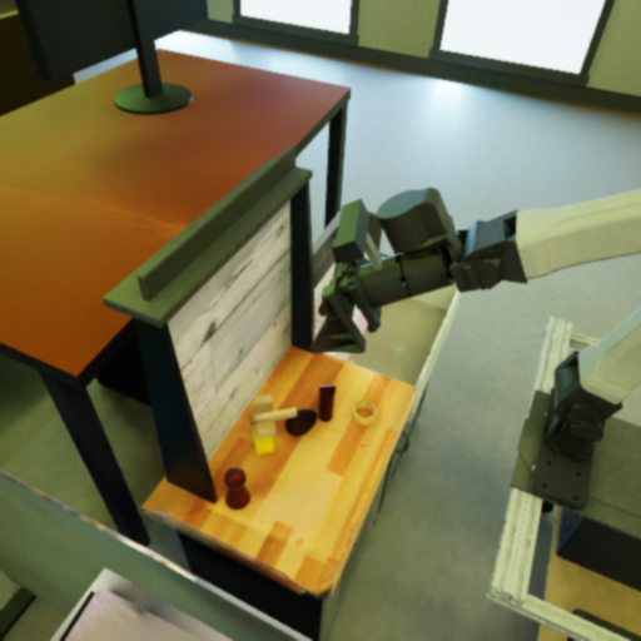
Query: Work out how far the dark red pointed cylinder at pixel (327,403) is from the camera's viewpoint. Report lengths in m. Leave out the unit.
Result: 0.848
Query: Distance from camera to the long wooden stick at pixel (288,411): does it exceed 0.4m? Write 1 for yes and 0 for no.
Result: 1
Query: quick q: the surface at (235,94) under 0.6m from the cam? Write 1 for yes and 0 for no.
Result: 0
Query: Farther one, the surface at (123,448) or the surface at (24,626)?
Result: surface at (123,448)
Query: From where this photo was taken, how far away is the surface at (462,493)? Report lengths in m. Leave out the unit.
Result: 1.385
Query: farther from camera: the surface at (614,624) or the surface at (572,425)?
Result: surface at (614,624)
Query: distance from camera to the surface at (441,543)? Report lengths in m. Leave out the unit.
Result: 1.286
Query: need distance the surface at (462,493) to the dark red pointed cylinder at pixel (327,403)
Report lengths in m. Leave out the unit.
Result: 0.723
